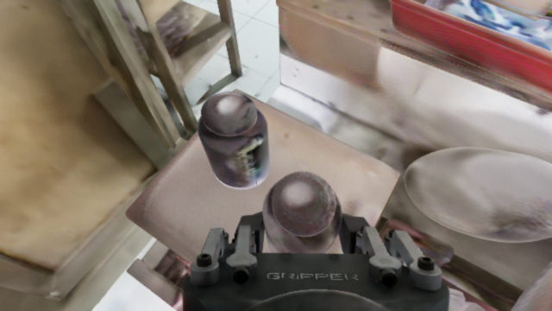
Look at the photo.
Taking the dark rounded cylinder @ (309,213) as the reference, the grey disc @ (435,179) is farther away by 21 centimetres.
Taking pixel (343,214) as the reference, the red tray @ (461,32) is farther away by 13 centimetres.
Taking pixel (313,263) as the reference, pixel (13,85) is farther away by 69 centimetres.
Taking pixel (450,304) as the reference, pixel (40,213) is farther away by 81 centimetres.
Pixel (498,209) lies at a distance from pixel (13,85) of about 103 centimetres.
